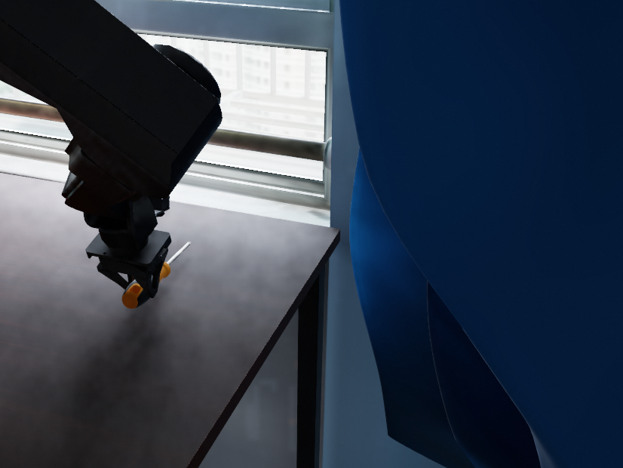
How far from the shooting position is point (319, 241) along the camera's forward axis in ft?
3.853

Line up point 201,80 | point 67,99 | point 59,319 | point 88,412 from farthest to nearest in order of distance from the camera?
point 59,319, point 88,412, point 201,80, point 67,99

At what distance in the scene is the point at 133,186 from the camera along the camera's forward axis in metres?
0.593

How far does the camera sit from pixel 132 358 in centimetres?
87.7

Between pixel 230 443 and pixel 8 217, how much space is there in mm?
743

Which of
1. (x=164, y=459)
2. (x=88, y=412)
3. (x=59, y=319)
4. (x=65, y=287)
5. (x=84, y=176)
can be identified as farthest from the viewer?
(x=65, y=287)

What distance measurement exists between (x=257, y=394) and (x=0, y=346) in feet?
2.295

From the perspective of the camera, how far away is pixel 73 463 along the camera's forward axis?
0.718m

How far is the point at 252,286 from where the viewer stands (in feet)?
3.412

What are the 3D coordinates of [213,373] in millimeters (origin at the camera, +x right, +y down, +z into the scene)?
(-128, 179, 855)

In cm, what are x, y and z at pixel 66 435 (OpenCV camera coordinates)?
(-28.1, 22.9, 75.4)

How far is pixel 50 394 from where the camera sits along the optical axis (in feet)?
2.664

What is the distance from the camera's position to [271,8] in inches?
46.24

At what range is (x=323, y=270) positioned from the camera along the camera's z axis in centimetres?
123.4

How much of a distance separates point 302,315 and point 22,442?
0.605 metres

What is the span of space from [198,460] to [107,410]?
0.434 feet

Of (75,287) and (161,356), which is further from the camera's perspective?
(75,287)

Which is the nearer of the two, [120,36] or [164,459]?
[120,36]

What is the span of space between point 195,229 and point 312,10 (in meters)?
0.456

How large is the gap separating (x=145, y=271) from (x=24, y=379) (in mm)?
201

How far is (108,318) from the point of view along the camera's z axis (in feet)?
3.131

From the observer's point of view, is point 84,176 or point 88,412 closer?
point 84,176

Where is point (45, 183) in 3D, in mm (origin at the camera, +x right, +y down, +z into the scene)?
(-567, -107, 1379)
